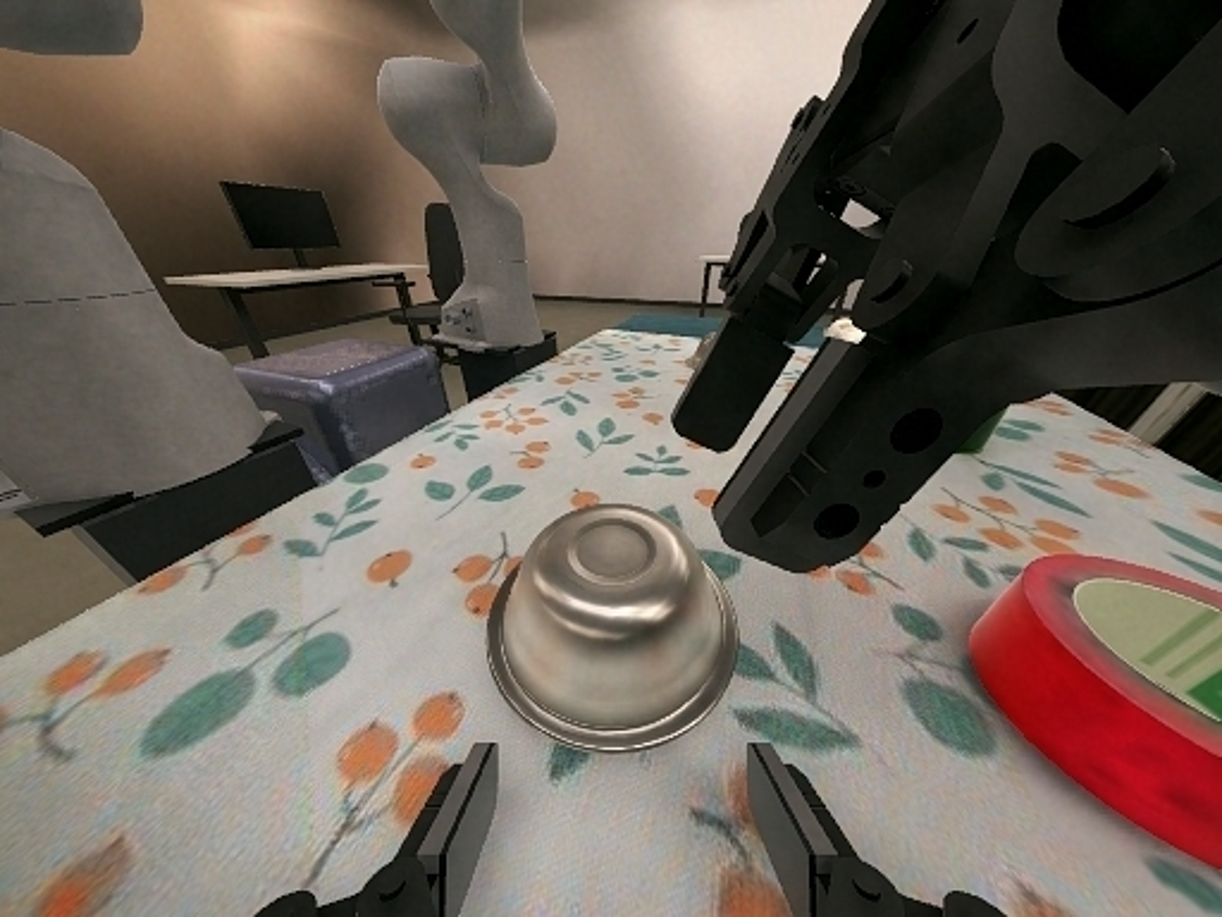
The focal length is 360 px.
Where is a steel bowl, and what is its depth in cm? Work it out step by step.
Position in the image: (616, 583)
Endpoints: (527, 550), (699, 722)
Span in pixels = sqrt((699 - 527)**2 + (722 - 550)**2) = 243 px
Real span ~ 10.5 cm
Distance from the camera = focal length * real span / span in pixels = 360 * 10.5 / 243 = 15.6 cm
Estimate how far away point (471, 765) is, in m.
0.106
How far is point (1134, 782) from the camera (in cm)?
12.1
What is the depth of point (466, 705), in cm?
15.9
